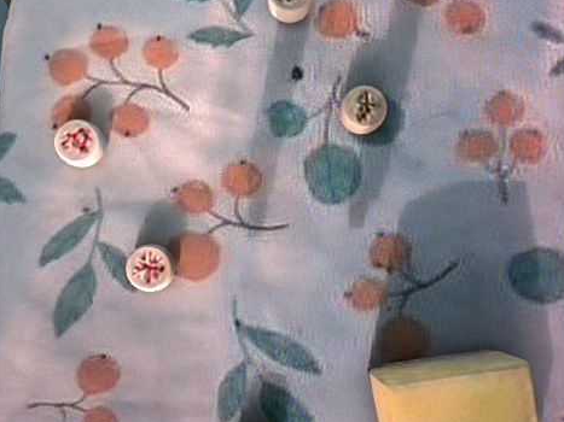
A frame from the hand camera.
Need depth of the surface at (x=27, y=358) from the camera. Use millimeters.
Around 182 mm
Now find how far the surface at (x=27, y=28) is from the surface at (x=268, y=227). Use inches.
Around 6.9 in
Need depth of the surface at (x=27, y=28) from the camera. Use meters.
Around 0.211 m
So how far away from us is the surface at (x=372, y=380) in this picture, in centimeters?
Around 18.1 cm
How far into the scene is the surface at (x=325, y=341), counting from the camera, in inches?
Around 7.6 in
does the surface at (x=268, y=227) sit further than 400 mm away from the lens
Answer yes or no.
No
